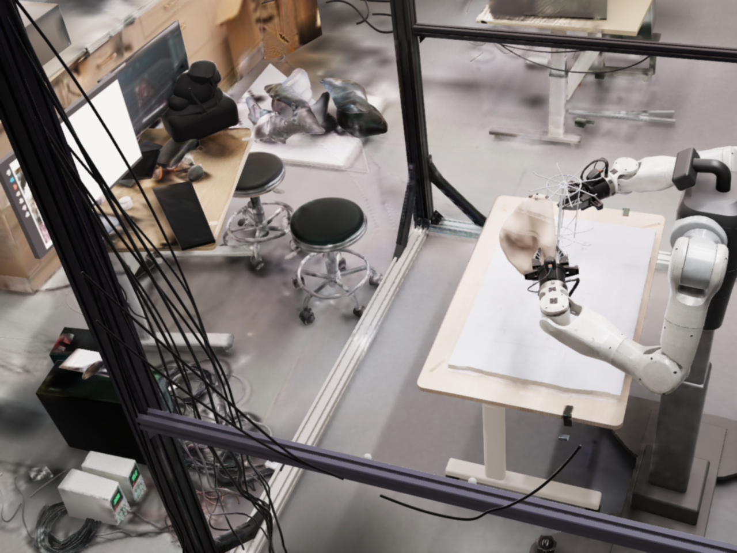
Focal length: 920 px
Range to the wire hook stand seen at x=563, y=184? In centimetres, please. 273 centimeters.
Give an estimate of the distance between the point at x=652, y=377 and the wire hook stand seen at x=563, y=184. In centimetres, please. 71 centimeters.
Does the point at x=513, y=239 sit beyond the 160 centimeters mark from the camera? Yes.
In this image, is the point at x=716, y=310 over 600 centimeters away from the camera? No.
Report the depth value at the point at x=715, y=290. In centimetres, please. 215 centimeters.
Compute the depth of the point at x=652, y=377 in camera coordinates. In centimetres, please. 226 centimeters.
